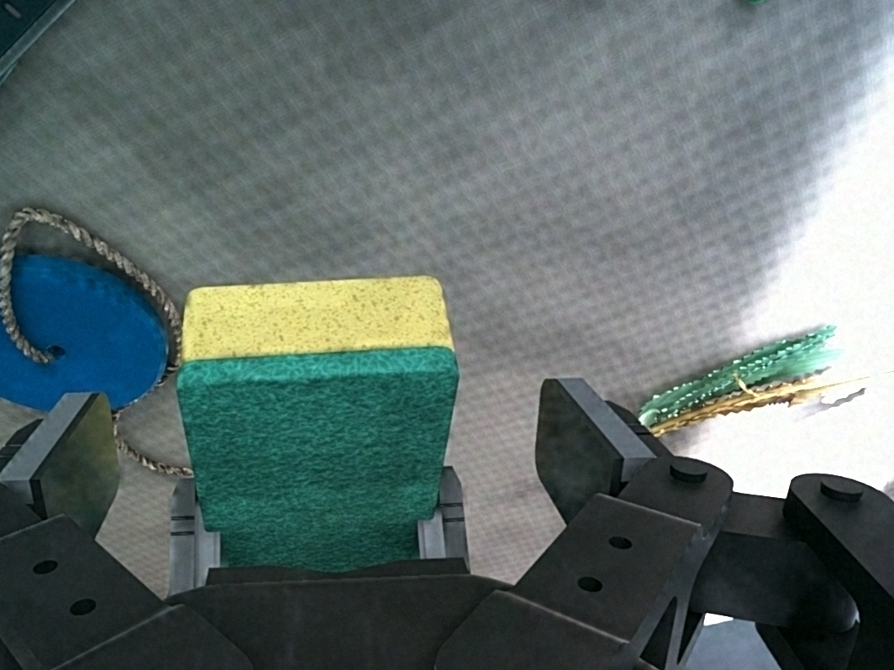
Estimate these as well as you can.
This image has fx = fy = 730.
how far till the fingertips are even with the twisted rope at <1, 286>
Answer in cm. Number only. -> 17.7
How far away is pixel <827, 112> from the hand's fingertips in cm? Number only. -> 27.7
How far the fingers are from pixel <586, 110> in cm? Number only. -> 20.8
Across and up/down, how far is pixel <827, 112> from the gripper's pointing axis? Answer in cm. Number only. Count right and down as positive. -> [21.0, -5.5]
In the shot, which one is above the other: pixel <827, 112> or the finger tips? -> pixel <827, 112>
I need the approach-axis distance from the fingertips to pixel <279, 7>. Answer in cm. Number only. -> 14.6
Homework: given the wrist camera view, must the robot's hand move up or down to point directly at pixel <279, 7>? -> up
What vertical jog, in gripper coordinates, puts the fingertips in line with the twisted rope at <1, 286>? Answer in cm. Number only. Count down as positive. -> 1.5
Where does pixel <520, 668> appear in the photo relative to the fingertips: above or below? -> below
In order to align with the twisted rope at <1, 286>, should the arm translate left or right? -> left
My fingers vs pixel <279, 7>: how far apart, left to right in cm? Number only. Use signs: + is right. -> -1.3
